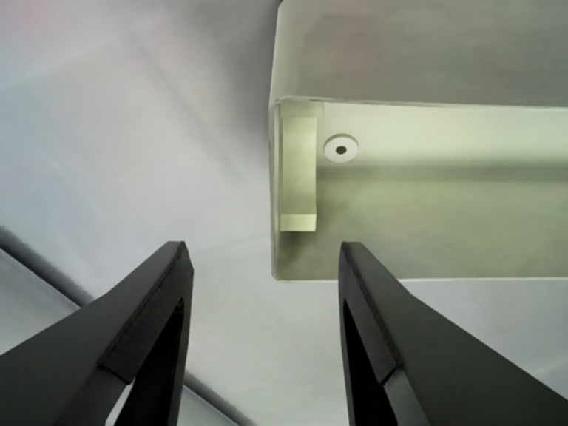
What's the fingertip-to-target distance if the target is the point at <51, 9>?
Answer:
It's 133 mm.
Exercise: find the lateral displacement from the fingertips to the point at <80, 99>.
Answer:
Around 79 mm left.
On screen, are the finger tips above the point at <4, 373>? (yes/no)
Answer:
Yes.
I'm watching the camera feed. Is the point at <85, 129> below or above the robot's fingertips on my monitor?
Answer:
The point at <85, 129> appears above the robot's fingertips in the frame.
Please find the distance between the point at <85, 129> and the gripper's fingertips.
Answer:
Around 140 mm, I'd say.
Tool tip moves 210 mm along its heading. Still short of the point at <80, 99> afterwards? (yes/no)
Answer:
no
